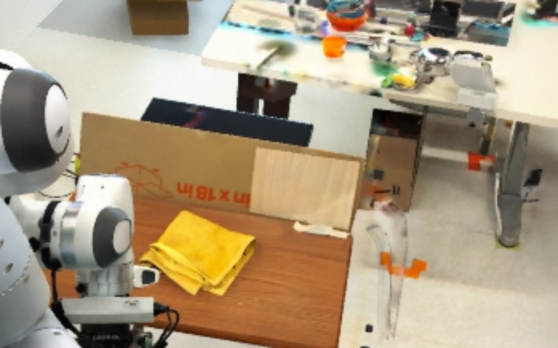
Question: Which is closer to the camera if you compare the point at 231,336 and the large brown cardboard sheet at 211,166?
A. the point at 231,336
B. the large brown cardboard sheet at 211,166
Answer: A

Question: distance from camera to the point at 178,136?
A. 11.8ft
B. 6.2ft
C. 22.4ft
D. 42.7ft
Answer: B

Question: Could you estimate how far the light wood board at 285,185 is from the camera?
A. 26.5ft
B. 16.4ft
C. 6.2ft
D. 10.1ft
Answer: C

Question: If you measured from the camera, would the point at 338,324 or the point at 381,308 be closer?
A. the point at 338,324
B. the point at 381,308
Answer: A

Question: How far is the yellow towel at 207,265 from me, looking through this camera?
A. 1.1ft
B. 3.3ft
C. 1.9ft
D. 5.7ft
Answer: D

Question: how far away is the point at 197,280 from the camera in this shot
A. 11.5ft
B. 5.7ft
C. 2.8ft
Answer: B

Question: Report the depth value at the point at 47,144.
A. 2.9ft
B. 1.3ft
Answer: A

